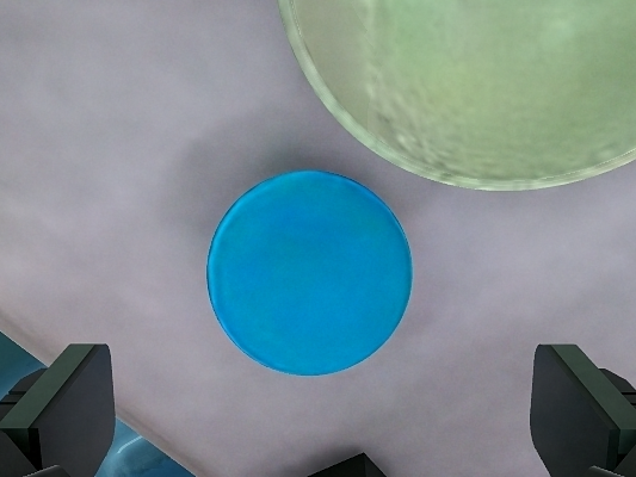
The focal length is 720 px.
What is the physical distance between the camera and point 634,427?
10.7cm

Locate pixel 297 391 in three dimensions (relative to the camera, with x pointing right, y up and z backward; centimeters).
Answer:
(-0.9, -6.5, -30.4)

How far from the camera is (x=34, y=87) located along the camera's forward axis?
22.5 centimetres

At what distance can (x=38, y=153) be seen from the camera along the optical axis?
0.238 meters

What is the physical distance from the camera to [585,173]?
184mm

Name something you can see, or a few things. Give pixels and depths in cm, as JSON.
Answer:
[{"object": "blue ball", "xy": [335, 287], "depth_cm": 19.6}]

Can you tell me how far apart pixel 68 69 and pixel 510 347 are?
196mm

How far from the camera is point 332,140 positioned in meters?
0.238

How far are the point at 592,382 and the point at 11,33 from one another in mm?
188

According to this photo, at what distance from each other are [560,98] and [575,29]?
0.020 meters

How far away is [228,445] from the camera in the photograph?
1.059ft

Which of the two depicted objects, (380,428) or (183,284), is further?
(380,428)

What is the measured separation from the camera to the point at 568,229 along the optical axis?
0.260 meters

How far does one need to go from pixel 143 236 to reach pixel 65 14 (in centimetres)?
8.1

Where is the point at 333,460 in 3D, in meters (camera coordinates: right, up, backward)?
(0.007, -0.102, -0.330)

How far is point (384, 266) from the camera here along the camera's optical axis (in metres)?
0.204

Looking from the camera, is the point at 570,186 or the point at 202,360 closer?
the point at 570,186

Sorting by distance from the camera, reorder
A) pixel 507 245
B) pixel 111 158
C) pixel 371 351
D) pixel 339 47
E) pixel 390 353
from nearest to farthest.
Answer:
1. pixel 339 47
2. pixel 371 351
3. pixel 111 158
4. pixel 507 245
5. pixel 390 353
